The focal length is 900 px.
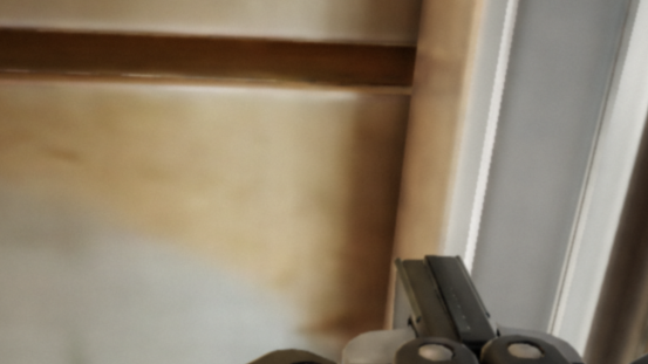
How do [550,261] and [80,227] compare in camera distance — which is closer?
[550,261]

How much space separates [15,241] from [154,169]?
1.98 inches

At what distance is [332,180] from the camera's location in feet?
0.881

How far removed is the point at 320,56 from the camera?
0.884 ft

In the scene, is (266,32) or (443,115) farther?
(266,32)

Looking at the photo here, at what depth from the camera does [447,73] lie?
20.7cm

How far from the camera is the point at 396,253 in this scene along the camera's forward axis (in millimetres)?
272

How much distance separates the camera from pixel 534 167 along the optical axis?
0.195 m

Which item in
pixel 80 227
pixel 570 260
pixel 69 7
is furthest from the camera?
pixel 80 227

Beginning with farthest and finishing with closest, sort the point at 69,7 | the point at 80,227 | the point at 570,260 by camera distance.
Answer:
the point at 80,227
the point at 69,7
the point at 570,260

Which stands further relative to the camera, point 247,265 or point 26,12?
point 247,265

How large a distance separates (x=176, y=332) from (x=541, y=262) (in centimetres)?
13.5

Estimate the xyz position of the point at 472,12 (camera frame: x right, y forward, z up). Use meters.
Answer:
(0.030, 0.184, 0.035)

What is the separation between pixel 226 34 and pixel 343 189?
5.9 centimetres

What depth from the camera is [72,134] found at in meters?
0.257

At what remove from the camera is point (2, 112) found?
0.253 m

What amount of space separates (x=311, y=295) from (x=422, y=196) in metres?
0.071

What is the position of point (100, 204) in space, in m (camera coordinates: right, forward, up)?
(-0.067, 0.269, -0.007)

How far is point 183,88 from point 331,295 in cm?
8.4

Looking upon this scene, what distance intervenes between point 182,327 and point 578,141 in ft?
0.503

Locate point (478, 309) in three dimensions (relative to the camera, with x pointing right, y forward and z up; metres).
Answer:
(0.025, 0.144, -0.020)

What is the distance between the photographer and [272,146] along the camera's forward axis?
26.2cm

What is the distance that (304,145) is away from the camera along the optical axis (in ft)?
0.861
